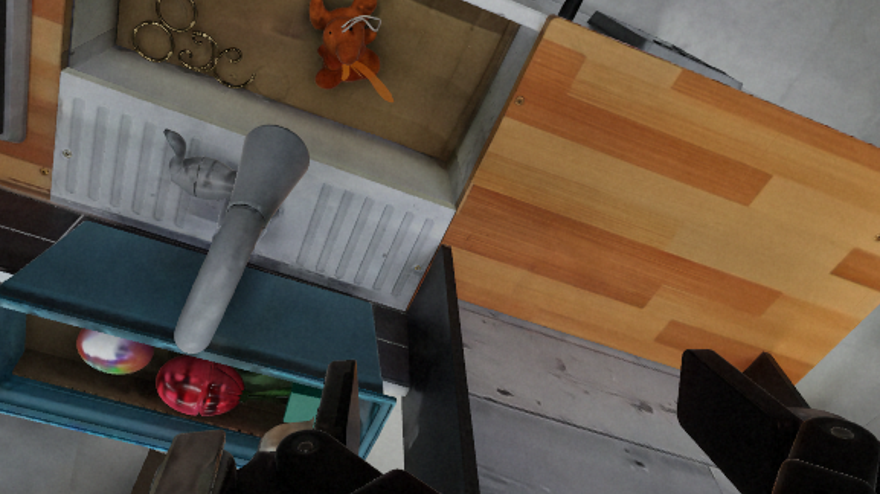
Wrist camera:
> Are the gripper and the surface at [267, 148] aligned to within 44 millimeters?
No
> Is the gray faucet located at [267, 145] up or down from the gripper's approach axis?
up
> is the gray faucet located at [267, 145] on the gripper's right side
No
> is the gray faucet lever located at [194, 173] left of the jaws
Yes
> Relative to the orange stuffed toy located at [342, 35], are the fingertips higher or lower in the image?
Lower
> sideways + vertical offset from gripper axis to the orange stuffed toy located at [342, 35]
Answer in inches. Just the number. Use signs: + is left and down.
2.9, -4.7
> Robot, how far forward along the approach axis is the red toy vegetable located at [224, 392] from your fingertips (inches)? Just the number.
7.7
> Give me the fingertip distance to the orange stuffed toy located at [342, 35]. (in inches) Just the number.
14.5
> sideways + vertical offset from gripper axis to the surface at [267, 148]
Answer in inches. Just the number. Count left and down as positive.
3.9, -1.9
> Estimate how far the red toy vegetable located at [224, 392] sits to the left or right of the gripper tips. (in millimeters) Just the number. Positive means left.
146
